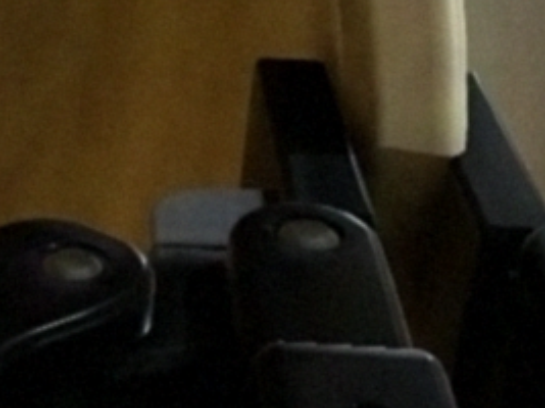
In this photo, of the spot at 43,56 and the spot at 509,382, the one closer to the camera is the spot at 509,382.
As far as I can tell, the spot at 225,290 is 127 millimetres from the camera.
Measured from the camera, the closer of the spot at 378,253 and the spot at 223,160 is the spot at 378,253.
Along the camera's viewing axis, the spot at 417,258 is 153 millimetres out.
Along the camera's viewing axis, the spot at 192,272 is 129 millimetres out.
Taking depth into account, the spot at 43,56 and the spot at 192,272 are 136 millimetres apart.
